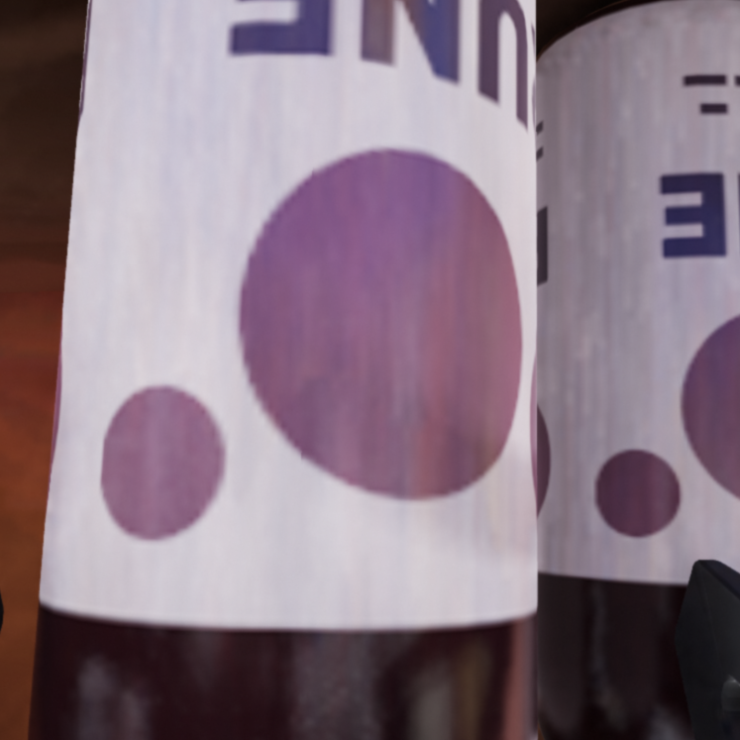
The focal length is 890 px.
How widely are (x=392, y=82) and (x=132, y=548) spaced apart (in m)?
0.058

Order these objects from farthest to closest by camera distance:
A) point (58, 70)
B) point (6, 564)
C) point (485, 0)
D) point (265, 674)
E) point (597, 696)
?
1. point (6, 564)
2. point (58, 70)
3. point (597, 696)
4. point (485, 0)
5. point (265, 674)

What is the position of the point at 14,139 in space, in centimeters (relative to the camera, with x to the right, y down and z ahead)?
(-11.0, -7.1, 27.3)

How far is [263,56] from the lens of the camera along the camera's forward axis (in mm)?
98

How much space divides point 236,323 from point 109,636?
3.5 centimetres

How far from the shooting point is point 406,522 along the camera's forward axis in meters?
0.093

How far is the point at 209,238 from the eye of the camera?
9.5cm

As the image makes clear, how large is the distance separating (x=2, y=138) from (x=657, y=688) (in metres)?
0.238

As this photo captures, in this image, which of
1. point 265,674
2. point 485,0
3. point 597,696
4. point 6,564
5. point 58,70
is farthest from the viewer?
point 6,564

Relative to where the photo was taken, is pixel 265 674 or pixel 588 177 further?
pixel 588 177

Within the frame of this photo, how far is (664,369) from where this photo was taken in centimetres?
16.8

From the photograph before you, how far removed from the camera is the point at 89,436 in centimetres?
9.9

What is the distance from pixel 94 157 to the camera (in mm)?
107

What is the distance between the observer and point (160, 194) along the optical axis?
98mm

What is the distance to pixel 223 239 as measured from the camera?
0.312 feet

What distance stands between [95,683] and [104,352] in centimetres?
3.5

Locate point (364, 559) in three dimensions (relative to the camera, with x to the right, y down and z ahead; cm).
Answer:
(-0.1, 1.9, 9.0)

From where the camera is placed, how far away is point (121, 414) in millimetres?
96

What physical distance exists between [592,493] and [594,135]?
0.073m

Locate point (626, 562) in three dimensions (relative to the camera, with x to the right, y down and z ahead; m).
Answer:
(0.048, 0.036, 0.166)

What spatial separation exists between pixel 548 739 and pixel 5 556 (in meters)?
0.351

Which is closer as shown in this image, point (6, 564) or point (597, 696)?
point (597, 696)
